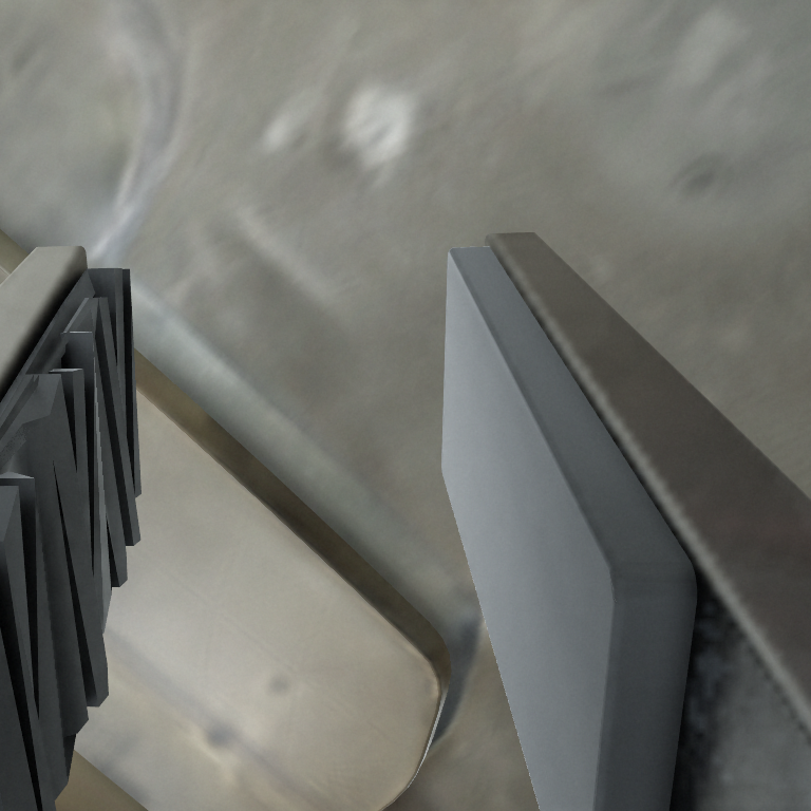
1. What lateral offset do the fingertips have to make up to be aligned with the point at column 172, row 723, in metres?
left: 0.021 metres
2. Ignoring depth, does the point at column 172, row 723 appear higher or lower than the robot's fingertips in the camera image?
lower
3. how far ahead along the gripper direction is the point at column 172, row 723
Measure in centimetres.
9.1 centimetres
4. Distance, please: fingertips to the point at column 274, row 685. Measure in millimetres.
132 millimetres
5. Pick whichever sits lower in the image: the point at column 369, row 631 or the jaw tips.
the point at column 369, row 631
